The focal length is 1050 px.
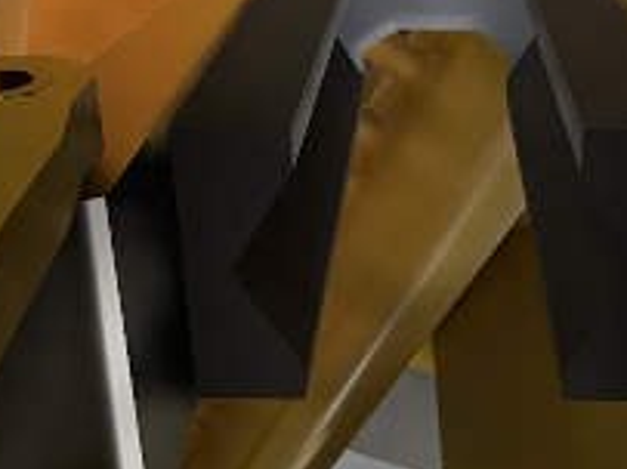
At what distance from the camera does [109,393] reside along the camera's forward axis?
58 mm

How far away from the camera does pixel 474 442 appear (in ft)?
2.307

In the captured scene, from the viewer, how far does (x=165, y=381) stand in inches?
2.59

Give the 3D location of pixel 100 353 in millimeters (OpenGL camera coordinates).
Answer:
(-11, -6, -57)

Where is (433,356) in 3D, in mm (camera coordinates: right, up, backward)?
(96, -96, -824)

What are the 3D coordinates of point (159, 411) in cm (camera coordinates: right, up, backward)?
(-0.9, -1.1, -6.4)

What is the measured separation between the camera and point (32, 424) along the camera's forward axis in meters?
0.059

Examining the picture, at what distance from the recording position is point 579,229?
81mm

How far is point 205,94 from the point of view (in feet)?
0.235

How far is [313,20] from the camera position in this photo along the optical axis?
89 millimetres

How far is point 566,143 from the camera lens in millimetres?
95

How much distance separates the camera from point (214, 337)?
0.072 metres
